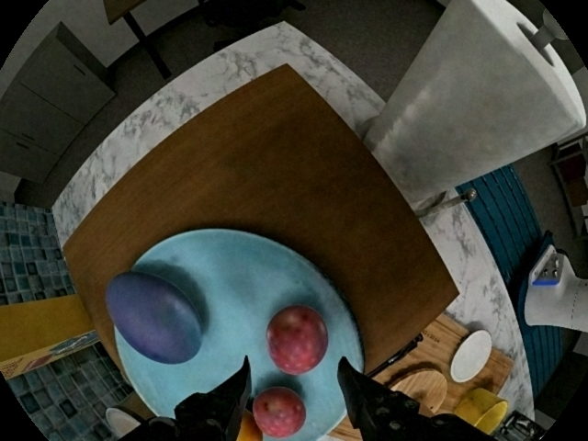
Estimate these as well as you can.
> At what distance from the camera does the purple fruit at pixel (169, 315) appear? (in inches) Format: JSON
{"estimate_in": 5.8}
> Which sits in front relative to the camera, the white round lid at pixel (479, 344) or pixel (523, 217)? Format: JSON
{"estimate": "white round lid at pixel (479, 344)"}
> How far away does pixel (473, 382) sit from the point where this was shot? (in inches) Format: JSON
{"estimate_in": 11.1}
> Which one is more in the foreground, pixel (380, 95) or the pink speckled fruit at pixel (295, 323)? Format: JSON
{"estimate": "pink speckled fruit at pixel (295, 323)"}
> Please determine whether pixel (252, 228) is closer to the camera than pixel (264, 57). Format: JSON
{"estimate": true}
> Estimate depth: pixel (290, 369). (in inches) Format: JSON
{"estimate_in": 5.9}
